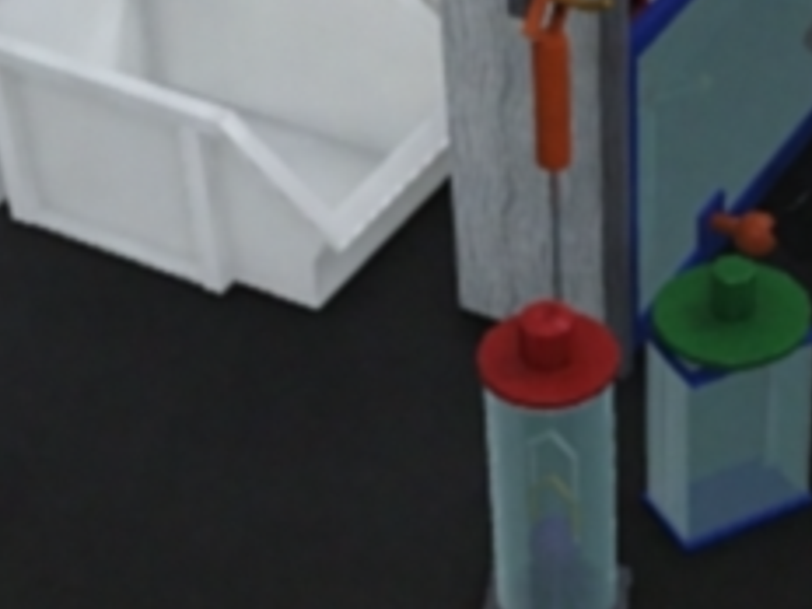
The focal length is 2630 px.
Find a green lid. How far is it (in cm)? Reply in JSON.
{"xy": [733, 316], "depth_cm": 111.7}
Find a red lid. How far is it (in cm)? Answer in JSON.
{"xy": [554, 344], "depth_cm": 105.0}
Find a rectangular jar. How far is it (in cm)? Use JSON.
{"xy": [733, 449], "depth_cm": 115.7}
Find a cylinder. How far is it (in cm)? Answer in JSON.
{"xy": [547, 516], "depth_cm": 109.6}
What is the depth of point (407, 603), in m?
1.18
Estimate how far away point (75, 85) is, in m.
1.30
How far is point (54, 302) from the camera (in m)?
1.35
